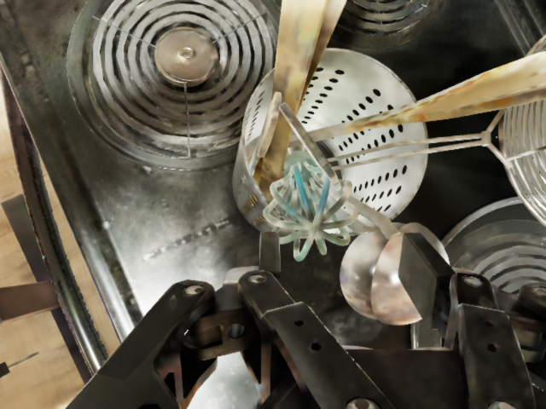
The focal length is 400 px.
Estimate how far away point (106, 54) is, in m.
0.41
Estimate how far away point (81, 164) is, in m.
0.41
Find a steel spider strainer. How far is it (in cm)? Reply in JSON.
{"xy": [525, 131], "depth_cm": 22.0}
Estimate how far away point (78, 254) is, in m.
1.26
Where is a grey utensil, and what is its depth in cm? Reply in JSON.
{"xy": [318, 158], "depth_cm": 17.8}
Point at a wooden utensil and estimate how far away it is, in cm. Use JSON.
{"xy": [512, 89], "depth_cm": 19.9}
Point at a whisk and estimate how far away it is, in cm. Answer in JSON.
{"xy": [305, 175], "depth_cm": 29.7}
